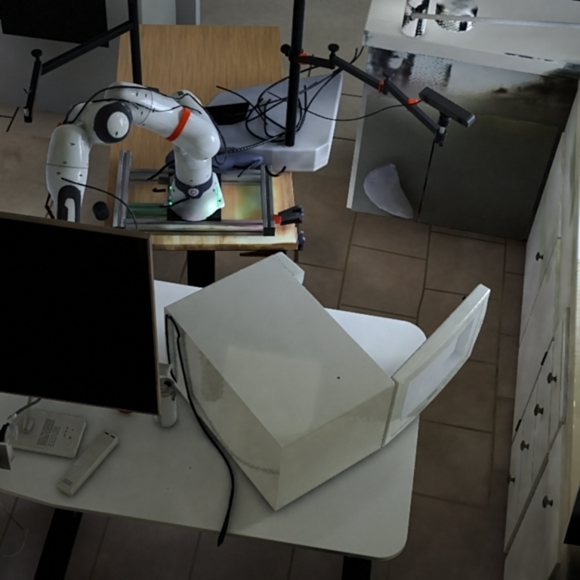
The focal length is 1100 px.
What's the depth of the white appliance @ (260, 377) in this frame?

2.73m

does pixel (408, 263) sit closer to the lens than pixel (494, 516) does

nope

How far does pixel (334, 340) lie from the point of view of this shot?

2.83m

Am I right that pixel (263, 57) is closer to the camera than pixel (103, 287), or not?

nope

